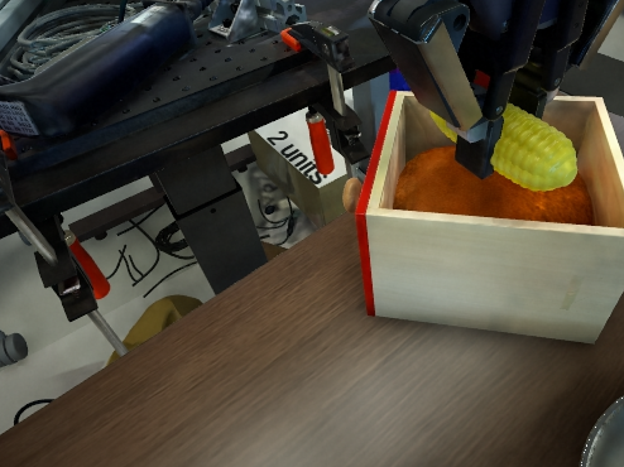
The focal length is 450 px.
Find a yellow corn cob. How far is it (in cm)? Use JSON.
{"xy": [550, 168], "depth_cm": 20.2}
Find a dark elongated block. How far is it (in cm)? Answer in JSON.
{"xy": [32, 105], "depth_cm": 31.7}
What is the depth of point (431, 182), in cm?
26.6
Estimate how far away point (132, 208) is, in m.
1.32
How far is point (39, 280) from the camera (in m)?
1.23
